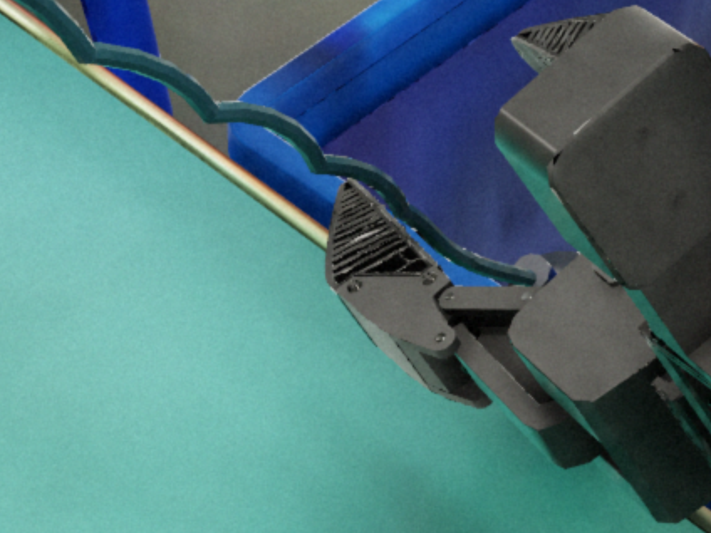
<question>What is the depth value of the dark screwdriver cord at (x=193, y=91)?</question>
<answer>0.733 m</answer>
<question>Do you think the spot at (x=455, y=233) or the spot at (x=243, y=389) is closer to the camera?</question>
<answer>the spot at (x=243, y=389)</answer>
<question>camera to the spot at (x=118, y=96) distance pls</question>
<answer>1.110 m</answer>
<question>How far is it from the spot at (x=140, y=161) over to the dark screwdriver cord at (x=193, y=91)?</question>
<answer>0.357 m</answer>
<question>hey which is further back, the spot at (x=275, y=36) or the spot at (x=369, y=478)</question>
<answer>the spot at (x=275, y=36)</answer>
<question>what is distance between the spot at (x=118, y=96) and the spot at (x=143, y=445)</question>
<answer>0.168 m</answer>
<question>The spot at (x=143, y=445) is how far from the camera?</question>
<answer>0.994 m</answer>
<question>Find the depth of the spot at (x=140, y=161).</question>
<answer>1.088 m</answer>
